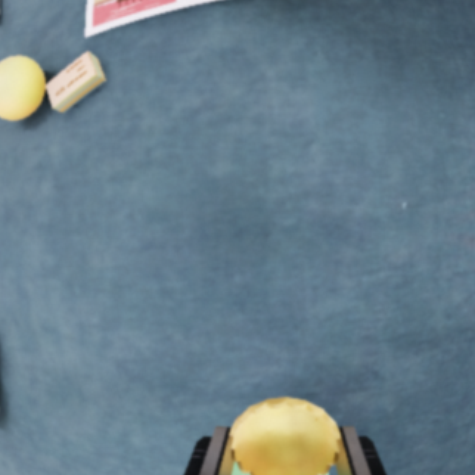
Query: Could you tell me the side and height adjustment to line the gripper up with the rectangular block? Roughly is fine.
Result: Adjust 15 centimeters to the left and 19 centimeters up.
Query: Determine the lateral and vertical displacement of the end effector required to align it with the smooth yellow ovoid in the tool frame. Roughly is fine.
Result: About 19 centimeters to the left and 19 centimeters up.
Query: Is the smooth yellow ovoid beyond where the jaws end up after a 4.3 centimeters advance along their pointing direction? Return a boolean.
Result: true
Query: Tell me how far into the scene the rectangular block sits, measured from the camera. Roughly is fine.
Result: It's 20 centimeters away.
